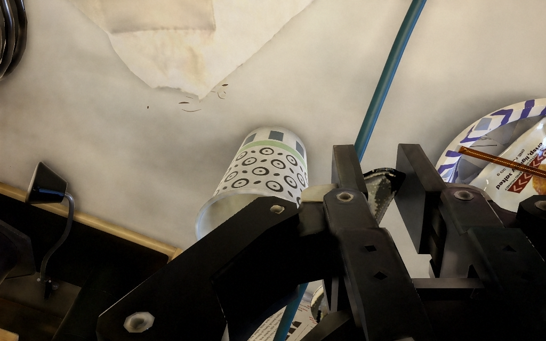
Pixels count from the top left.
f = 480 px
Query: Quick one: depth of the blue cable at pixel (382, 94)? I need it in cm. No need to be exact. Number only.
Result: 31
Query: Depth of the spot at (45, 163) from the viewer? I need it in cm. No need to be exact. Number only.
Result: 48
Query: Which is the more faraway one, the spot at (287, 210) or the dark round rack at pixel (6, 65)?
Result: dark round rack at pixel (6, 65)
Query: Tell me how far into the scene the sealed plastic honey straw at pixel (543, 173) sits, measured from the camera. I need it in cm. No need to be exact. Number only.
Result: 37
